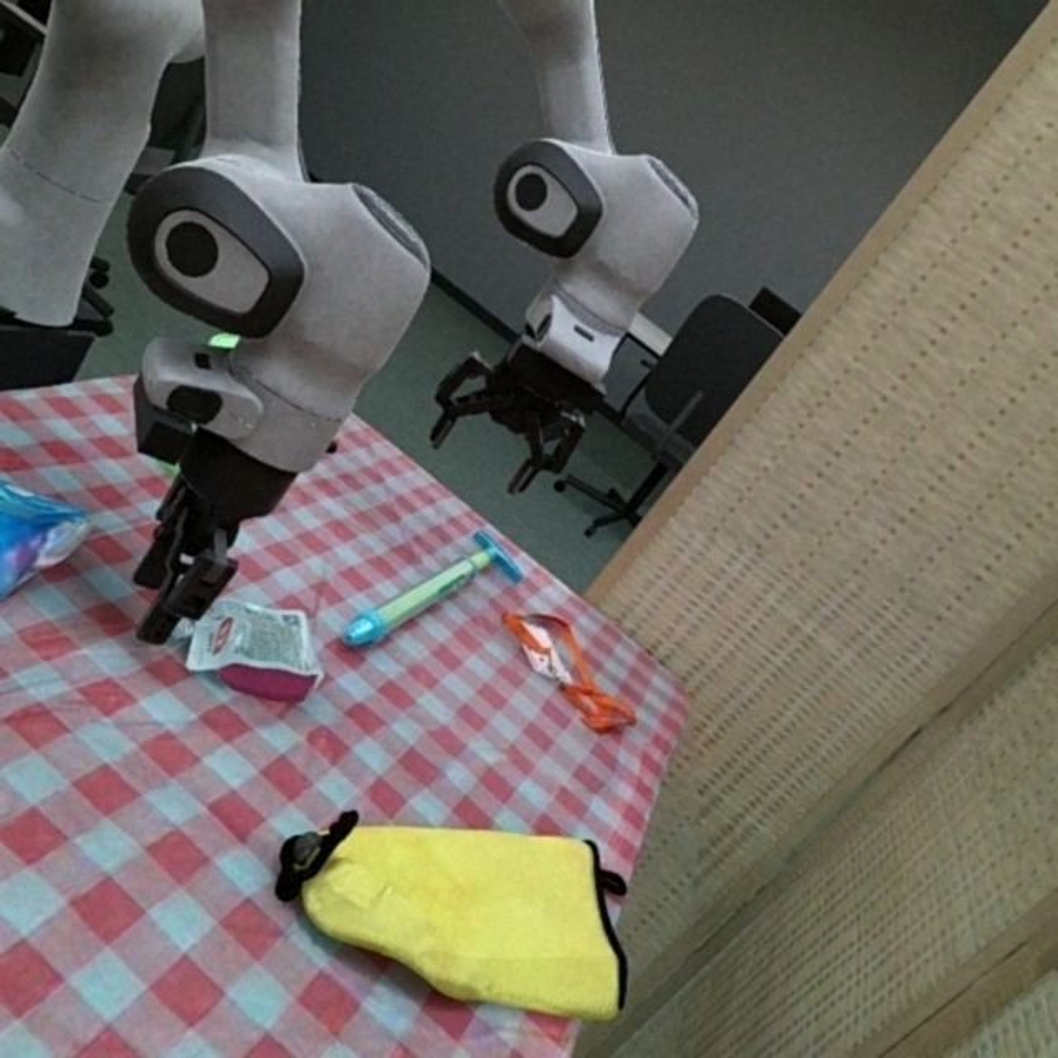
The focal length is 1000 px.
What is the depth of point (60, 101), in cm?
94.2
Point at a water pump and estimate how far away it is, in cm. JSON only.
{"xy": [371, 627], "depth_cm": 90.8}
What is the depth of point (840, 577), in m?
1.272
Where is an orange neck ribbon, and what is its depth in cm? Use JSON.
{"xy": [602, 723], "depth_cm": 107.1}
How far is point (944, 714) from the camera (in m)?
1.230
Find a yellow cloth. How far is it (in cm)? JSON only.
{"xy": [513, 908], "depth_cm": 71.9}
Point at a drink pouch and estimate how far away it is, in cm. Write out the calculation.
Position in the image: (258, 670)
Edges: (177, 634), (319, 662)
Size in pixels = √((319 − 177)² + (662 − 634)²) = 145 px
Real size ≈ 11.0 cm
Distance from the camera = focal length × real size / size in pixels = 1000 × 11.0 / 145 = 75.9 cm
